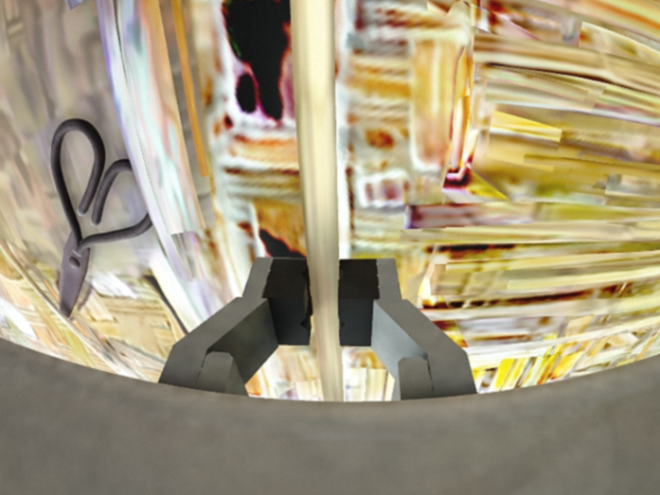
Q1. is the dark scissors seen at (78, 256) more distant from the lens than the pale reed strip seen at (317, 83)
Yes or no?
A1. yes

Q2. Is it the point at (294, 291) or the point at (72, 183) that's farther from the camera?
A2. the point at (72, 183)

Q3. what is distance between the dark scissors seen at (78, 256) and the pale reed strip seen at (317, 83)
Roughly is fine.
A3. approx. 19 cm

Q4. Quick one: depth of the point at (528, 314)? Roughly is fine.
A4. approx. 19 cm

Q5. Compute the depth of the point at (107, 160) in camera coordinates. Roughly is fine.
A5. approx. 14 cm

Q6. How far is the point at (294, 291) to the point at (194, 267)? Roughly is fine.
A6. approx. 12 cm

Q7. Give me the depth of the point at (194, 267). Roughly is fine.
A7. approx. 18 cm

